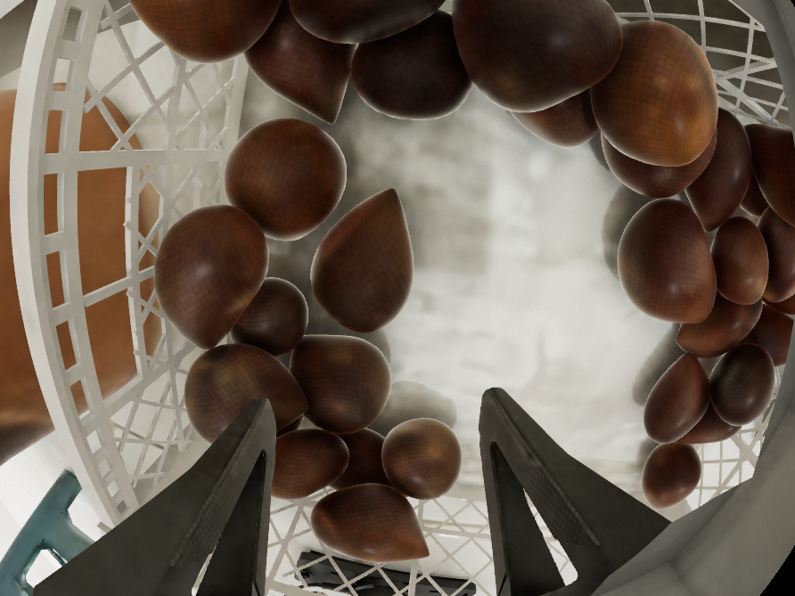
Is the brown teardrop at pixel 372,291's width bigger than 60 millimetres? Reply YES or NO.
NO

